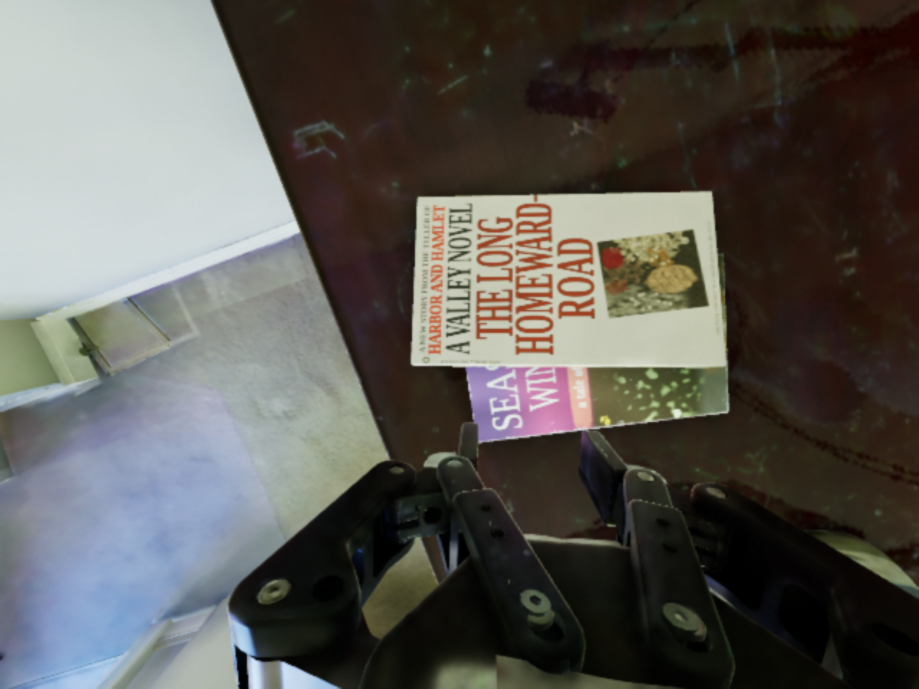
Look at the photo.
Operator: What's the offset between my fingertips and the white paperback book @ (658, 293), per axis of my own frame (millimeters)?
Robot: 80 mm to the right, 71 mm up, 56 mm forward
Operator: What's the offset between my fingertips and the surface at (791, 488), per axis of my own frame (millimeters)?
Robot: 223 mm to the right, 81 mm down, 113 mm forward
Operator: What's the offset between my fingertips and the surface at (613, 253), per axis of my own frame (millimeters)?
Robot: 56 mm to the right, 95 mm up, 63 mm forward
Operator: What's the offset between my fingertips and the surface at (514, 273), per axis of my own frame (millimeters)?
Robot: 2 mm to the left, 83 mm up, 60 mm forward
